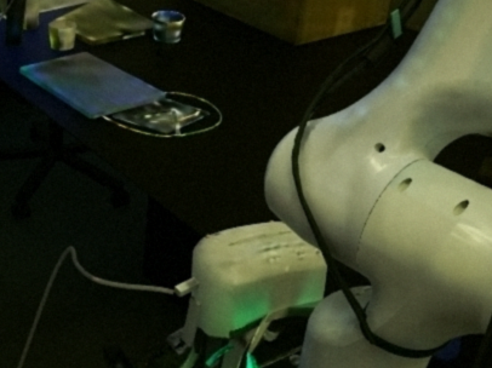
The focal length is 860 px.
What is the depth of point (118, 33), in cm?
229.5
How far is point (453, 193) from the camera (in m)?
0.66
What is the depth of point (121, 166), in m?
1.73
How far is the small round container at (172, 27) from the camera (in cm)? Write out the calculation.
Physical span ≈ 8.1 cm
Opposite edges: (152, 26), (182, 26)
Span in pixels = 182 − 152 = 30 px
Depth = focal length × physical span ÷ span in pixels = 860 × 8.1 ÷ 30 = 232.2 cm
